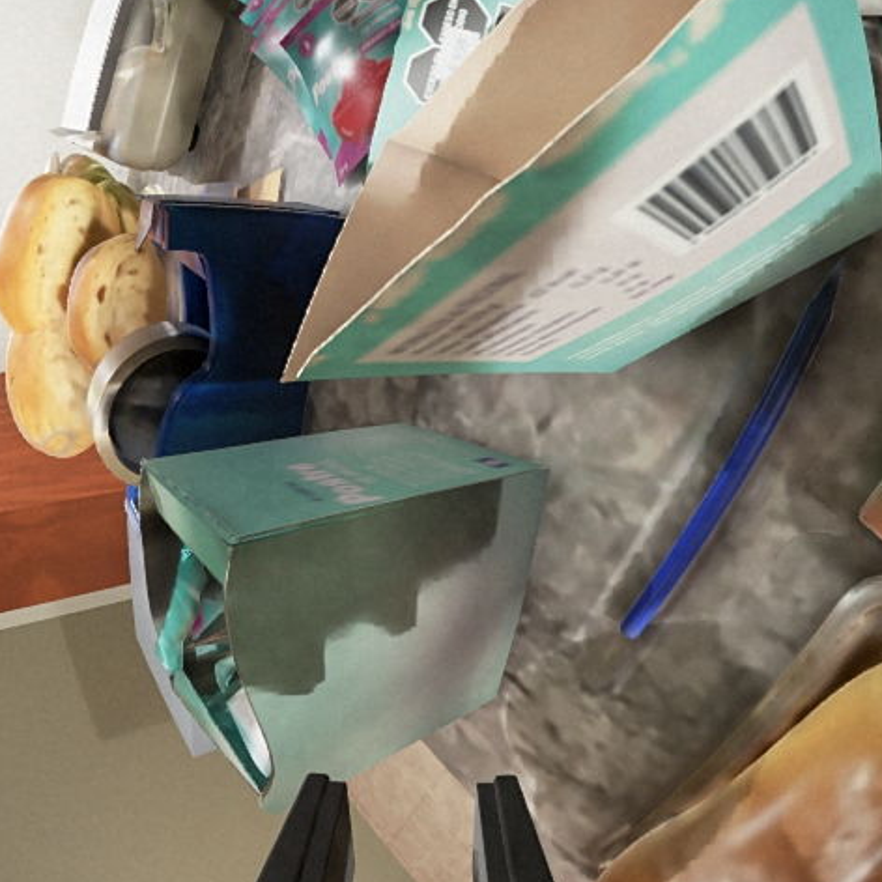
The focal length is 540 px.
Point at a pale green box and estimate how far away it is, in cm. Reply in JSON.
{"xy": [350, 641], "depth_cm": 14.3}
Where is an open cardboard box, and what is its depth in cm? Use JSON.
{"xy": [516, 228], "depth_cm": 6.2}
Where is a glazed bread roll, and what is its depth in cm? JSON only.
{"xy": [856, 808], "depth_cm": 8.8}
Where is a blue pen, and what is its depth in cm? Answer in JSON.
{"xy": [649, 600], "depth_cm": 16.8}
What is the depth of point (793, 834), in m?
0.095
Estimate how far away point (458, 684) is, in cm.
20.4
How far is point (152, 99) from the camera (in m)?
0.350
